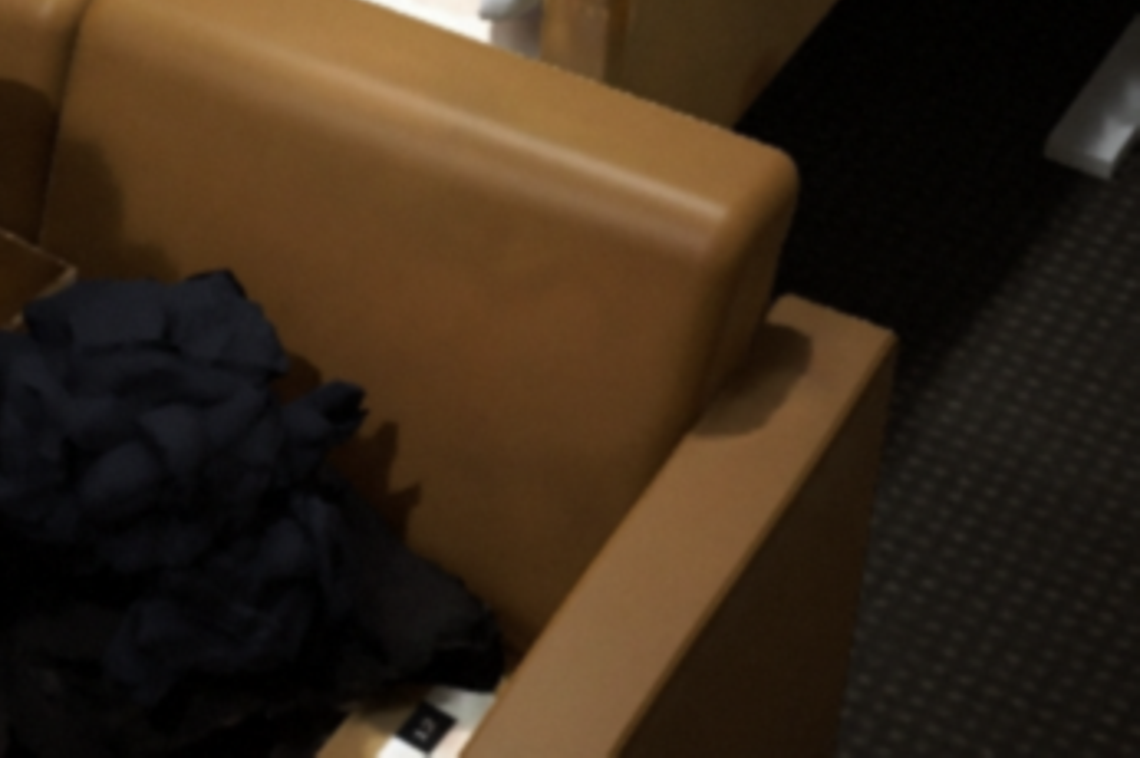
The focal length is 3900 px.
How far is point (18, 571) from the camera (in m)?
3.043
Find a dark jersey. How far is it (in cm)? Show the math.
Position in the image: (232, 565)
Endpoints: (26, 333), (356, 652)
Size in pixels = √((356 − 26)² + (652 − 333)²) = 459 px
Actual size ≈ 35.9 cm
Distance from the camera = focal length × actual size ÷ size in pixels = 3900 × 35.9 ÷ 459 = 305.0 cm
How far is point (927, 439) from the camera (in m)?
4.040
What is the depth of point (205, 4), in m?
3.174
